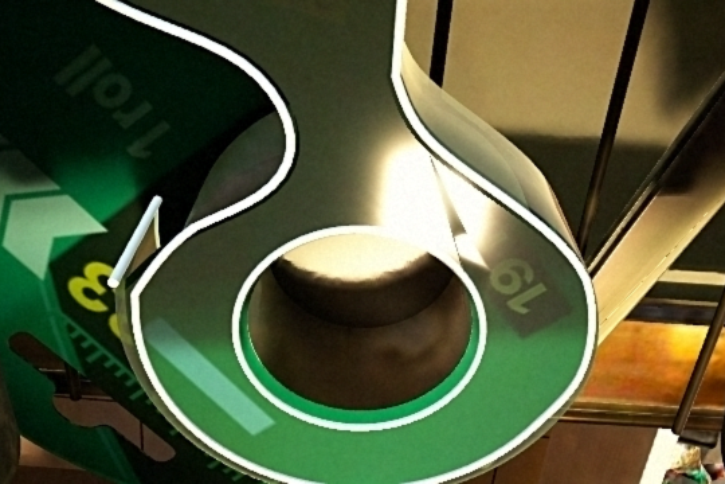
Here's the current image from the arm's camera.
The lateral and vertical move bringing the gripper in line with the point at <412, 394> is 0.005 meters right and 0.015 meters down.
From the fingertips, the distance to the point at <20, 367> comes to 0.067 meters.
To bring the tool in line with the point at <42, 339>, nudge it left.
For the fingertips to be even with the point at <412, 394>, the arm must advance 0.005 meters.
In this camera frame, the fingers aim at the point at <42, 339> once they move down.
